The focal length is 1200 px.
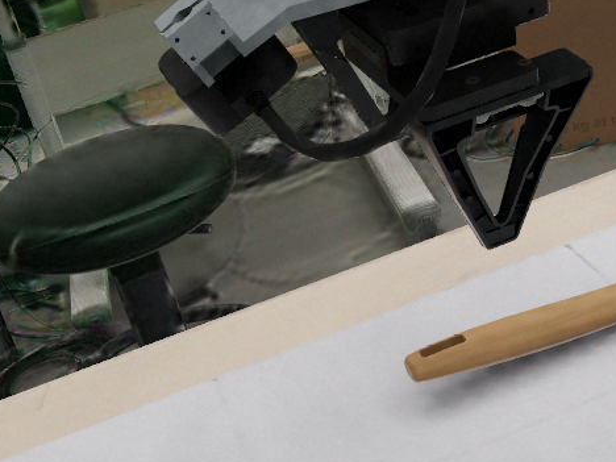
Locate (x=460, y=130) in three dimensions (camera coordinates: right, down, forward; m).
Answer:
(0.053, -0.035, 0.421)

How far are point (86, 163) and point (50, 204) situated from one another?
0.103m

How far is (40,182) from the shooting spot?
1478 mm

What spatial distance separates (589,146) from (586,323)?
164.1cm

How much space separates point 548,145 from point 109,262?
945 mm

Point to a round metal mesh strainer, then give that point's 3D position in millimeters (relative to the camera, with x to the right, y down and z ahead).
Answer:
[557,317], at (117, 41, 561)

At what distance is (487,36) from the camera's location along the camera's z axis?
1.386 ft

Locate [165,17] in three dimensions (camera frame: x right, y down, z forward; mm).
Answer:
(-49, -74, 414)

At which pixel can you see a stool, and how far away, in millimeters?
(74, 209), 1378 millimeters

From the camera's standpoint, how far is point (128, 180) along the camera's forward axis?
1.411 metres

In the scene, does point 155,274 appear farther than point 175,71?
Yes

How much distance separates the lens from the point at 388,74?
42.0cm

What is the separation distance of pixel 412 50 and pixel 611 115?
177.7 centimetres

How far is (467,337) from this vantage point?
557 mm

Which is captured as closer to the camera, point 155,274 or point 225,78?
point 225,78

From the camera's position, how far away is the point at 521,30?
205.5cm

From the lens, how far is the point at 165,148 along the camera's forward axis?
1475mm

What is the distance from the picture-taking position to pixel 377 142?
339 mm

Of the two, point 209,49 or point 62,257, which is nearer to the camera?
point 209,49
